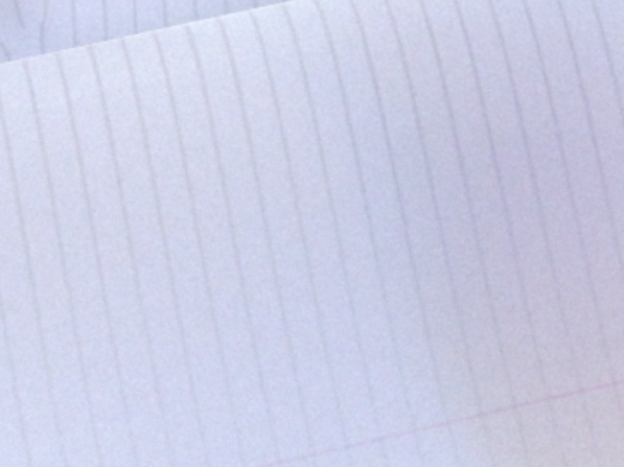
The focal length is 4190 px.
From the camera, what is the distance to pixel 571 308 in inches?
40.78

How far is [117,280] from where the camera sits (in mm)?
1036

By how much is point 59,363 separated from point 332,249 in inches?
2.88

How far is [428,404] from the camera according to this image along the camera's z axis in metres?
1.024

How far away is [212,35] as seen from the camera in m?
1.065

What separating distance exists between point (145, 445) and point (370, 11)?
0.131 metres

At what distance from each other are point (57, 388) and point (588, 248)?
13.6 cm

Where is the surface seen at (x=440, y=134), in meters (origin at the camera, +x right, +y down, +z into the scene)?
(0.032, -0.025, 1.048)

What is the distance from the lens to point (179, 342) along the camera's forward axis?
103.1 centimetres

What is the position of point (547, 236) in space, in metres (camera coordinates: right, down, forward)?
(0.059, 0.001, 1.042)

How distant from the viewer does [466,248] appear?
1040mm

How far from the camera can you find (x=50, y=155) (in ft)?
3.424

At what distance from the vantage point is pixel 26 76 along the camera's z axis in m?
1.058

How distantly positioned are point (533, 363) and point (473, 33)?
89 millimetres

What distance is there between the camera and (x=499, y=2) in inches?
41.98

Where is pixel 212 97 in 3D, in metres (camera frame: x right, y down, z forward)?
(-0.025, -0.034, 1.051)
